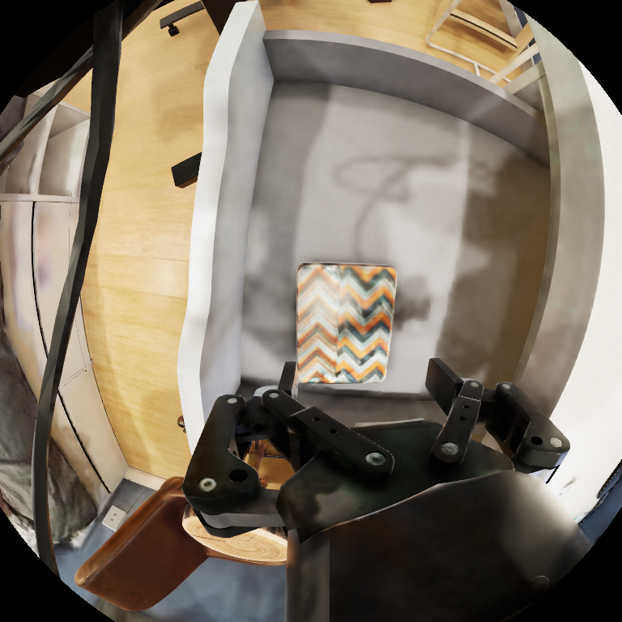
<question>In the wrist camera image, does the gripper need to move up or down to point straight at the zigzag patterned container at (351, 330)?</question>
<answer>up</answer>
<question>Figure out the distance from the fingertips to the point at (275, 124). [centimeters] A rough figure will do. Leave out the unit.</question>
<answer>21</answer>
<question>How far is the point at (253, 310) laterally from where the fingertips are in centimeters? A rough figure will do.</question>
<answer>9 to the left</answer>
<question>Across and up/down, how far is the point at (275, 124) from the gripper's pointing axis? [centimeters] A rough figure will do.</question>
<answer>7 to the left / 19 up</answer>
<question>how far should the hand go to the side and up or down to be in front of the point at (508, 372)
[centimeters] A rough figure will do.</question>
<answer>20 to the right / 5 down</answer>
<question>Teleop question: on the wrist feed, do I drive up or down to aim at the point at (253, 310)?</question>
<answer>up</answer>
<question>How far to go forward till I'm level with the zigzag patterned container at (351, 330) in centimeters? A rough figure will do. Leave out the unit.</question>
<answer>4</answer>
